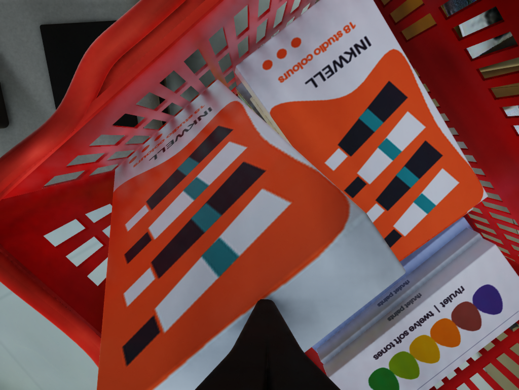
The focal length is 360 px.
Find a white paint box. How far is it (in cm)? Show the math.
Position in the image: (379, 306)
Edges: (318, 356), (476, 231)
Apparent size = √((476 − 318)² + (356 − 231)²) = 201 px
Physical size ≈ 21.1 cm
Distance = focal length × physical size / apparent size = 360 × 21.1 / 201 = 37.8 cm
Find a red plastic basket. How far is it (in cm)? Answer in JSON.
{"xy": [118, 89], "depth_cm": 16.8}
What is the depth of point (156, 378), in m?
0.113
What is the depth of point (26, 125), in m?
0.693
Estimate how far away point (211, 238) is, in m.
0.144
